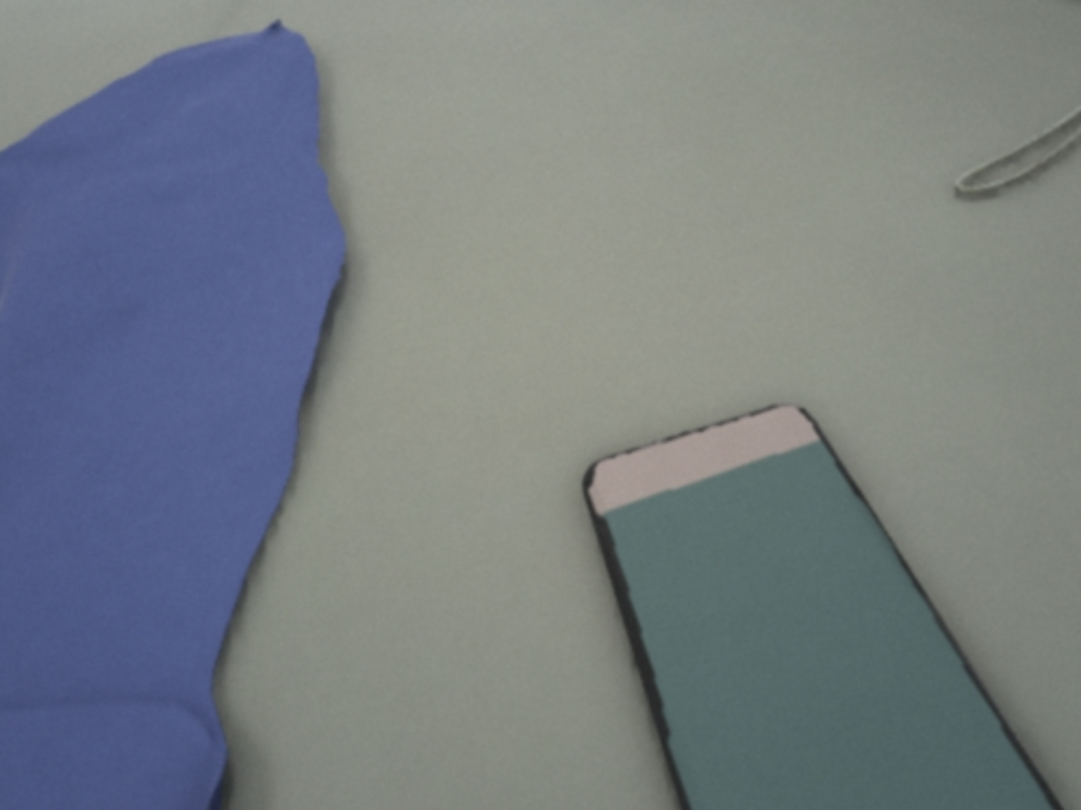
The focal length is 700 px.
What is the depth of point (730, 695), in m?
0.16
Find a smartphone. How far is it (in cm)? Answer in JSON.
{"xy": [880, 728], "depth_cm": 15.4}
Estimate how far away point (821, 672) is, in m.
0.16
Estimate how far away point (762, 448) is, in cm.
20.7
